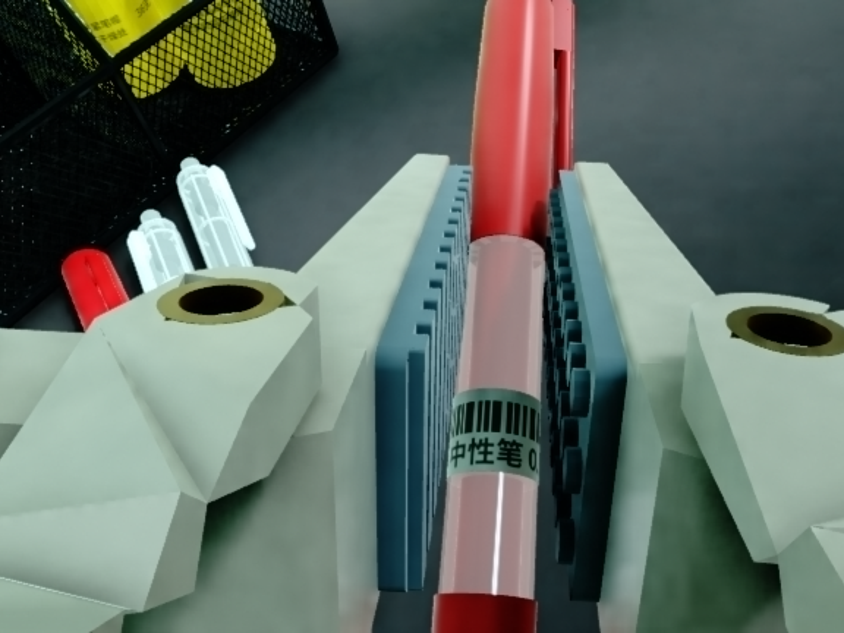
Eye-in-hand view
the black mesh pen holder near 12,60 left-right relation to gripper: left
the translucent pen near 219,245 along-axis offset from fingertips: 0.109 metres
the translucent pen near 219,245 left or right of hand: left
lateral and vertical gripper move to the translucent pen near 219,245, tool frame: left: 0.079 metres; down: 0.036 metres
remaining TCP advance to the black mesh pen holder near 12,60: 0.172 metres
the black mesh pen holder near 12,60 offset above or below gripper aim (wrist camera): up: 0.006 metres
